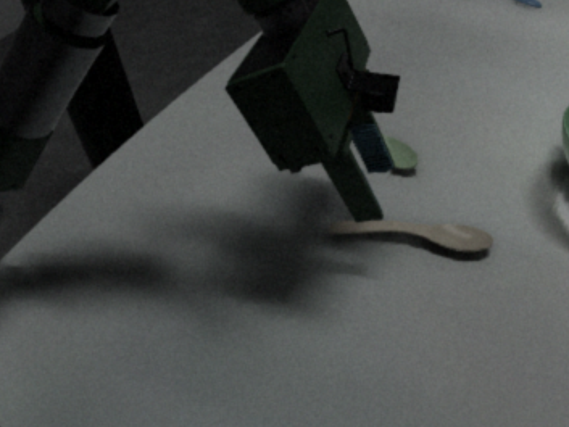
i need the depth for the beige spoon near <444, 232>
(Unit: cm)
=> 47.5 cm
So is the spot at <139, 261> further from the camera than 30 cm, would you say?
=> yes
What's the distance from my viewpoint to the spot at <421, 213>? (Unit: cm)
=> 50.6 cm
Can you tell if the spot at <461, 392> is closer to the camera than the spot at <516, 218>?
=> yes
Which of the spot at <163, 245> and the spot at <87, 78> is at the front, depth-wise?
=> the spot at <163, 245>
Not the pixel distance, the real one: how far is the beige spoon near <444, 232> from the spot at <461, 392>? (Unit: cm)
=> 15.9 cm
In three-dimensional space, how far apart are the spot at <139, 261> and the spot at <485, 2>? (Unit: cm)
=> 77.9 cm
Next, the distance between the spot at <87, 78> and the spot at <421, 213>. (Unit: cm)
=> 83.8 cm
